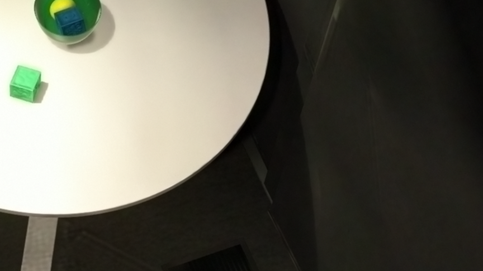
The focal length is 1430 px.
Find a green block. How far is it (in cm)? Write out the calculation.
Position in the image: (22, 82)
Edge pixels: (20, 99), (29, 68)
Apparent size = sqrt((29 - 20)^2 + (99 - 68)^2) = 32 px
True size: about 7.4 cm
Depth = focal length * true size / apparent size = 1430 * 7.4 / 32 = 330.7 cm
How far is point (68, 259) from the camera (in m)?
3.804
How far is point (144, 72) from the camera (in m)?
3.271
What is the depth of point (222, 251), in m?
3.872
